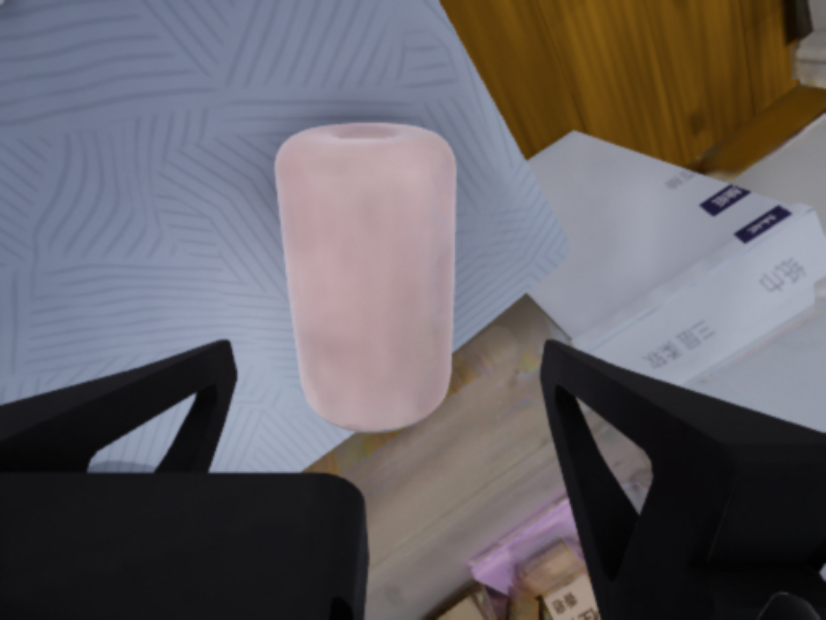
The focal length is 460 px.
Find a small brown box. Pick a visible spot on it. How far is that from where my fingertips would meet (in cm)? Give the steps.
Where the fingertips would meet: at (388, 357), depth ≈ 14.1 cm
Small brown box: at (542, 567), depth ≈ 52.8 cm
Forward = object depth - fingertip depth = 52.8 - 14.1 = 38.7 cm
Right of the fingertips ≈ 15.7 cm
Down from the fingertips ≈ 28.2 cm
Distance = √(forward² + right² + down²) = √(38.7² + 15.7² + 28.2²) = 50.4 cm
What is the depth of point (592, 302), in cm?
61.6
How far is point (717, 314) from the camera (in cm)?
57.0
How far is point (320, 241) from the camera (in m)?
0.140
